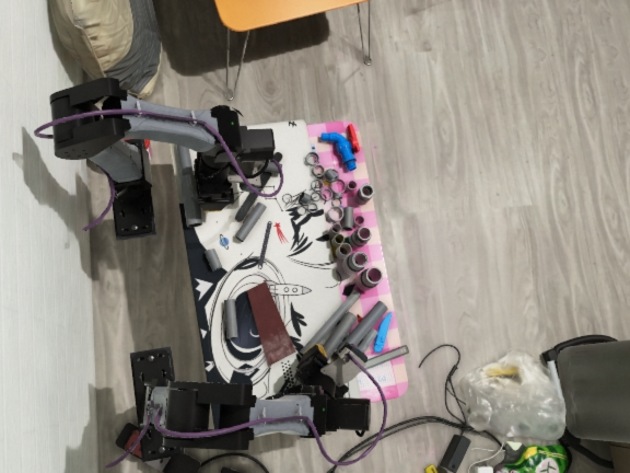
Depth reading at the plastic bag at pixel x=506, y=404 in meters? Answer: 1.70 metres
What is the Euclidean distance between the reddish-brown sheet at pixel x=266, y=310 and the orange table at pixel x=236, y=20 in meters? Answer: 0.67 metres
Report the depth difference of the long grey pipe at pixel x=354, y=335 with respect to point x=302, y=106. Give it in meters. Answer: -0.44 metres
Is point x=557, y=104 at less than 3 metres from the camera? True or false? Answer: True
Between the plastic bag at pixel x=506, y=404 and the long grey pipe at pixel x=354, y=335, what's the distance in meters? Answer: 0.53 metres
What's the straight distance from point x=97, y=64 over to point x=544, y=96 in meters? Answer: 1.21 metres
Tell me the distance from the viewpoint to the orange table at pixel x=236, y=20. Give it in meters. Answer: 1.58 metres
